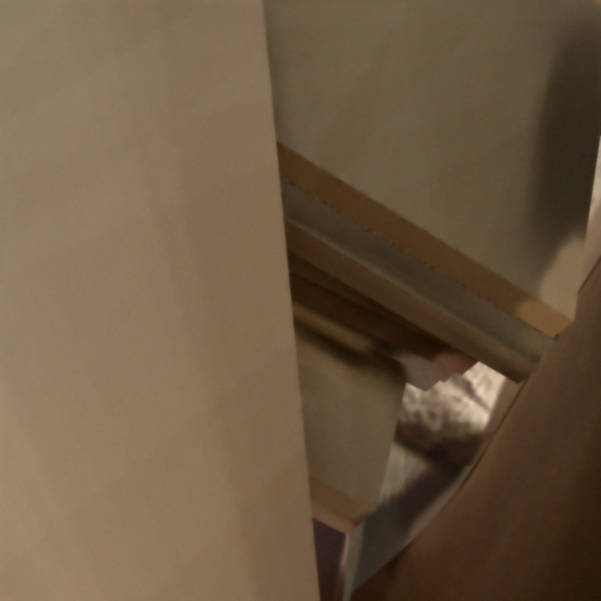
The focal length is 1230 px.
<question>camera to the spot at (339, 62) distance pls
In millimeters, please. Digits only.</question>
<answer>357</answer>
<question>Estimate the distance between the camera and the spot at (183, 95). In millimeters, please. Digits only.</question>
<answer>266</answer>
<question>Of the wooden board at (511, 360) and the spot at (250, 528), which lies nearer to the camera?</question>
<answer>spot at (250, 528)</answer>
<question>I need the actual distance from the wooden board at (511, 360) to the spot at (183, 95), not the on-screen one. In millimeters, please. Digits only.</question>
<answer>145</answer>
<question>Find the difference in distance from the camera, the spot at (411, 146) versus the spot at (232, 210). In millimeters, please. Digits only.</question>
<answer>85</answer>
